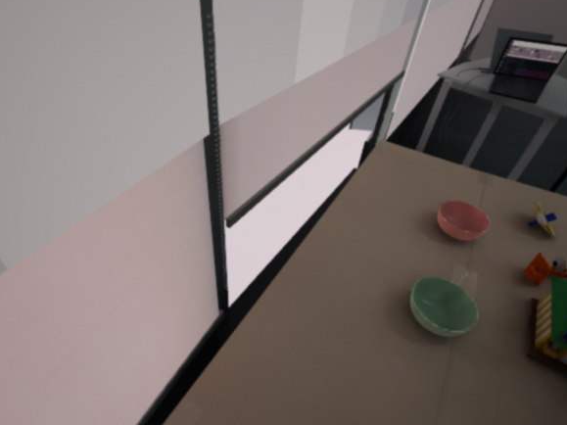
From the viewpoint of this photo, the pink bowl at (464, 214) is 95.0 centimetres away.
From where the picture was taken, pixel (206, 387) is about 57.0 centimetres away.
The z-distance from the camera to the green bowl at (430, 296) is 73.9 centimetres.
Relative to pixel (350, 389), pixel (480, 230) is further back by 31.5 centimetres.
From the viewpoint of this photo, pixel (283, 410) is 55.2 centimetres away.
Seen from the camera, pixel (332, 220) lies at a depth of 92.1 centimetres.
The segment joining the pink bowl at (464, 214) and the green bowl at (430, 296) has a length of 33.5 centimetres.
